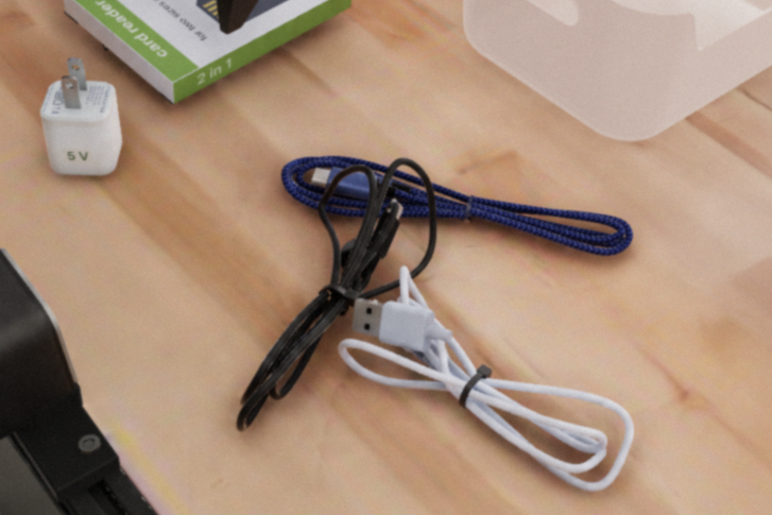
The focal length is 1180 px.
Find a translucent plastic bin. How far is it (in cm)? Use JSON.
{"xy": [606, 21], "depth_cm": 52.0}
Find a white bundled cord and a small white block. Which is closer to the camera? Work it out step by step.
White bundled cord: pixel (404, 321), depth ≈ 43.0 cm
Small white block: pixel (66, 112), depth ≈ 49.1 cm
Compare the depths: 43.0 < 49.1
Closer: white bundled cord
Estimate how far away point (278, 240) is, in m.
0.495
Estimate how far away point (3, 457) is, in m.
1.365
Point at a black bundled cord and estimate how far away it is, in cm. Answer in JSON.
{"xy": [360, 259], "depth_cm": 45.6}
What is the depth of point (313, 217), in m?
0.508
